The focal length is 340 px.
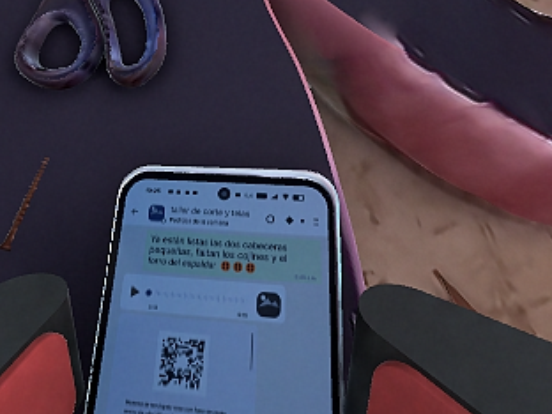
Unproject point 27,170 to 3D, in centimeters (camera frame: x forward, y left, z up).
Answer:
(15.2, 12.6, 1.9)

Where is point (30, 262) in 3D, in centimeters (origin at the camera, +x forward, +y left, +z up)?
(14.7, 11.5, -2.5)

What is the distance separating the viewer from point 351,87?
232 millimetres

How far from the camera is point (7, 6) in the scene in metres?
0.163

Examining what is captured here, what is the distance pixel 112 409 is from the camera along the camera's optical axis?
108mm

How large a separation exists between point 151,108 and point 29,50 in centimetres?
7.4

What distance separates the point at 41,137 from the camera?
15.5 centimetres

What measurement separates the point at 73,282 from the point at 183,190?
0.255 ft

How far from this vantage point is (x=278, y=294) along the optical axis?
117 mm

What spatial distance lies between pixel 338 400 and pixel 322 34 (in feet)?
0.623

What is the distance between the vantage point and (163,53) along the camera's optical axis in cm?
16.7

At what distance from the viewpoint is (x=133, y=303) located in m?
0.112

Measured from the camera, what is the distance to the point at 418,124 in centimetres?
22.4

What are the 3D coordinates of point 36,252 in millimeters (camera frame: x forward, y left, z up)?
(148, 114, -20)

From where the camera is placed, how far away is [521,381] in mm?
88

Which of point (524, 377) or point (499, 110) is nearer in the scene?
point (524, 377)

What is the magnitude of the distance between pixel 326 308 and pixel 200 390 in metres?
0.046

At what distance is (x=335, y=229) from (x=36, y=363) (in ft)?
0.300

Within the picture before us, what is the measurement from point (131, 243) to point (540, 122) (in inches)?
8.12

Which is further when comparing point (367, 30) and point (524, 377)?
point (367, 30)
